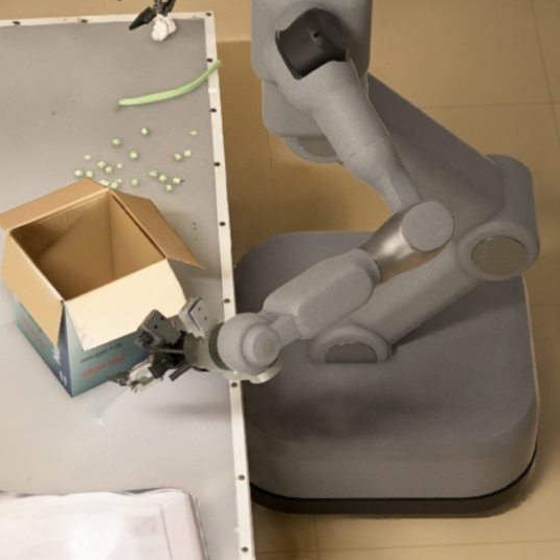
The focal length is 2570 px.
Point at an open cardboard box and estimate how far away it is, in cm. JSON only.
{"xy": [92, 239], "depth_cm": 452.0}
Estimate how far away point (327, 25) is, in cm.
410.7
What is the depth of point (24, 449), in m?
4.369
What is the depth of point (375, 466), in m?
4.801
